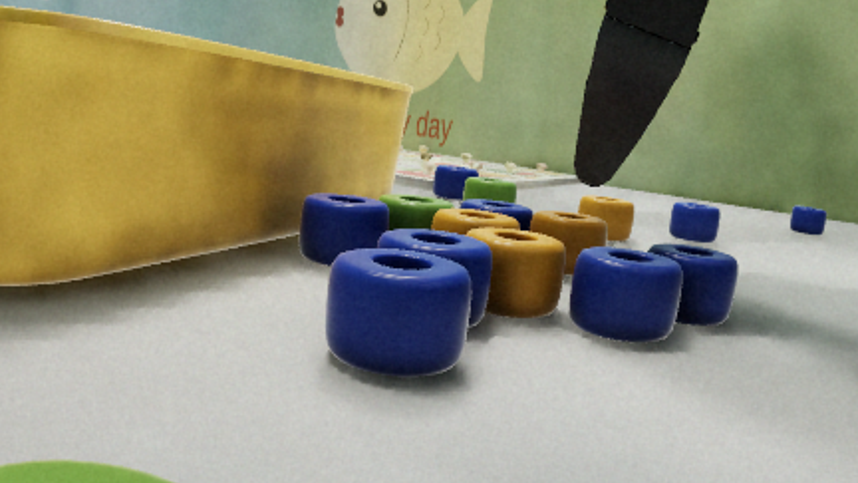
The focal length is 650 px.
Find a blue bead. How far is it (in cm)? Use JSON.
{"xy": [378, 287], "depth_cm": 11.1}
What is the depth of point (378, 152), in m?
0.26
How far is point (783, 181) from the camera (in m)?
0.64
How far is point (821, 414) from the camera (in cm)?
11.4
